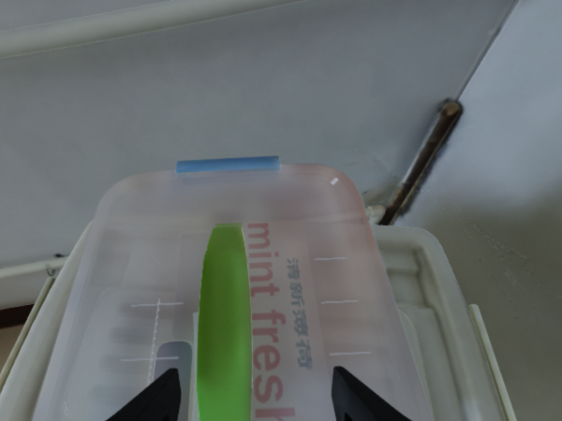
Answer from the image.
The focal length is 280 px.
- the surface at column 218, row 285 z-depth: 14.7 cm
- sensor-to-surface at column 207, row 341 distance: 12.6 cm
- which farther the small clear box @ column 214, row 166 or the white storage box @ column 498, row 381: the white storage box
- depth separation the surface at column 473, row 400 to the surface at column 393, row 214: 57.3 cm
